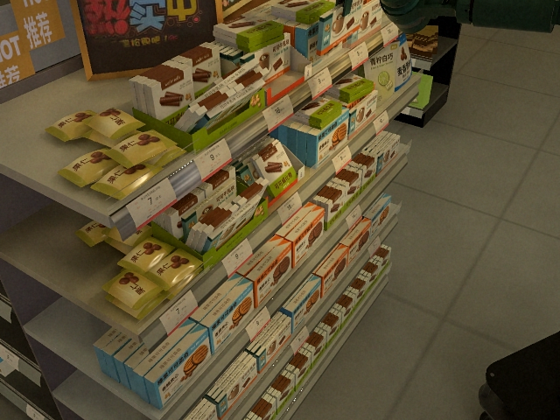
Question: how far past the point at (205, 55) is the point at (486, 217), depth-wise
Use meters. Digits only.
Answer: 1.8

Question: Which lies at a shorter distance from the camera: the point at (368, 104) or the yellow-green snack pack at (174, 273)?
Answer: yellow-green snack pack at (174, 273)

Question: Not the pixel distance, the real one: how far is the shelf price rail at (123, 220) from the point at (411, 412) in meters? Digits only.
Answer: 1.5

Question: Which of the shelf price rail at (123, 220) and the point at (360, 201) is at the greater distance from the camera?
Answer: point at (360, 201)

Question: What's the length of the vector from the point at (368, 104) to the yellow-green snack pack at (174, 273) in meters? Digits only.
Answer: 0.8

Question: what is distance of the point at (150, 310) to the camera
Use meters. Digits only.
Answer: 1.0

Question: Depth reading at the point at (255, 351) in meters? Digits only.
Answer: 1.5

